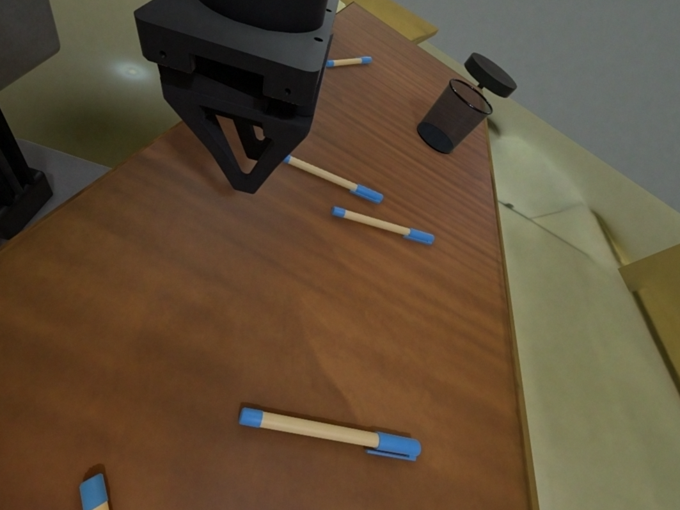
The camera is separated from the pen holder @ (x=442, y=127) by fifty centimetres.
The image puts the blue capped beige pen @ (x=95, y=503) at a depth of fifteen centimetres.
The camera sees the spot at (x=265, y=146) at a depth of twenty centimetres.
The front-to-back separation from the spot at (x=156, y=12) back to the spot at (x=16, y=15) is twenty-five centimetres.
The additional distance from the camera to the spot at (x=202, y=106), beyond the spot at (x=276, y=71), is three centimetres.
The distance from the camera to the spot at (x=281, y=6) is eleven centimetres.
